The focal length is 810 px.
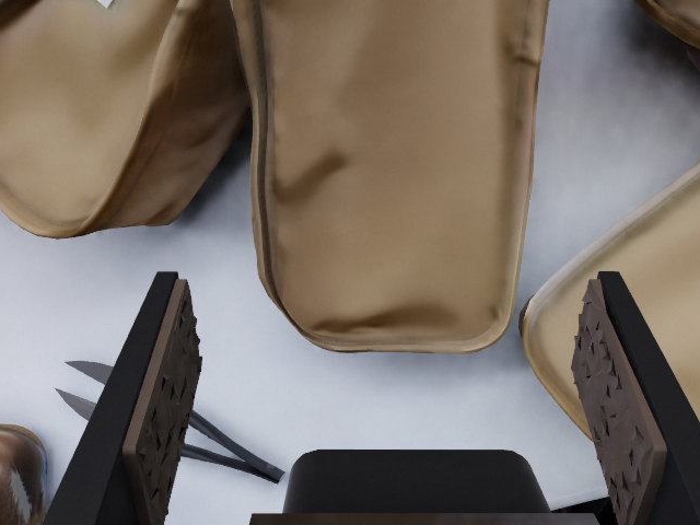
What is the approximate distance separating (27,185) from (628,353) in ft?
0.709

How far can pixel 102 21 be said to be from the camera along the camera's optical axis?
0.270 meters

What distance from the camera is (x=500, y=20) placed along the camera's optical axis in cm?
22.4

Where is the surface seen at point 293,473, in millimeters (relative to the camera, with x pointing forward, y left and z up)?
(77, 5, -20)

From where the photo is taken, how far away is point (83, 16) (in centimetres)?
27.4

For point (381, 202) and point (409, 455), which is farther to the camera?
point (381, 202)

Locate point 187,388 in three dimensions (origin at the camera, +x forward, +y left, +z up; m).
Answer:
(0.161, 0.032, -0.025)

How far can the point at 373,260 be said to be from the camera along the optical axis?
0.256m

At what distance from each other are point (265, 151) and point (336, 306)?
0.059m

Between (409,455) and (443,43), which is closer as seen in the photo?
(409,455)

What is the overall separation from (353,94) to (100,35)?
0.330ft

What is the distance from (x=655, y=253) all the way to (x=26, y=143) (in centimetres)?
21.5

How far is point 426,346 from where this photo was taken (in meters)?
0.271

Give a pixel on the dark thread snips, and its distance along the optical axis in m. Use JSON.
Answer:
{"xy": [205, 427], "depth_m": 0.329}

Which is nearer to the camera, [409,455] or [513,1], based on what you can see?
[409,455]

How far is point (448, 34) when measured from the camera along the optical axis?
223mm

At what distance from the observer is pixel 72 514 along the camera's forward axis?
0.114 m

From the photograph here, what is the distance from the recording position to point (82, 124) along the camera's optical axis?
276 millimetres
